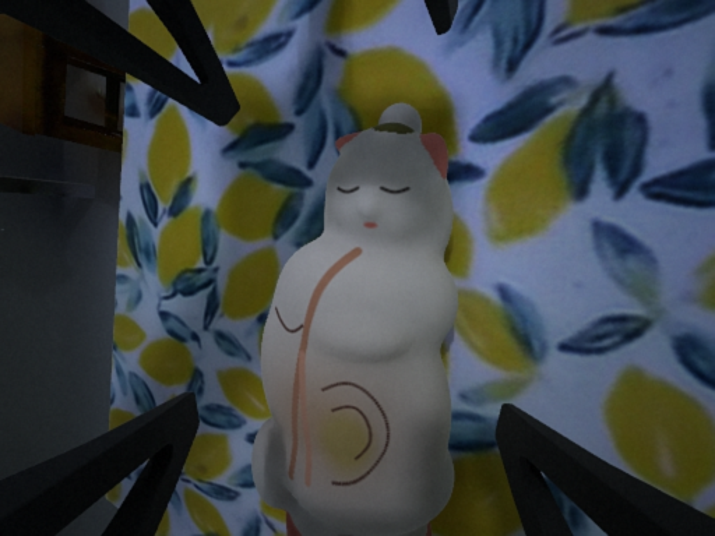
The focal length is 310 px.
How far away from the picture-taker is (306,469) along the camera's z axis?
0.138m

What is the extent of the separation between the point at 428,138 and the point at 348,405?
111 millimetres

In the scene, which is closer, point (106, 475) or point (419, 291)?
point (106, 475)

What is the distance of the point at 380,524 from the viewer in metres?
0.129

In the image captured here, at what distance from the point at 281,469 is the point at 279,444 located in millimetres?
11

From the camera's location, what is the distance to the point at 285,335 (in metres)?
0.140

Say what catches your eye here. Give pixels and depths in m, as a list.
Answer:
- tall white figurine [323, 374]: 0.129 m

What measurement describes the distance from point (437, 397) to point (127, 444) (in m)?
0.103

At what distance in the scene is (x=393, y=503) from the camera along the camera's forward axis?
0.421ft

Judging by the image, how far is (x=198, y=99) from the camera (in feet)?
0.401

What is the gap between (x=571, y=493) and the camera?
0.231ft

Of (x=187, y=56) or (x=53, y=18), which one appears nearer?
(x=53, y=18)

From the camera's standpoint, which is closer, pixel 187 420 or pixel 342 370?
pixel 187 420

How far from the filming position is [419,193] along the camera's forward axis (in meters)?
0.120

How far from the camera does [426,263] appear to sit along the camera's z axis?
0.128 metres

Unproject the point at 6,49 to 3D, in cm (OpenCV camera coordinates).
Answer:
(-86.6, -53.9, 77.6)

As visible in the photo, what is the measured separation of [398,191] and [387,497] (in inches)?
4.83

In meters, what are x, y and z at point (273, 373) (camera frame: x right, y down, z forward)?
(-0.038, 0.047, 0.141)
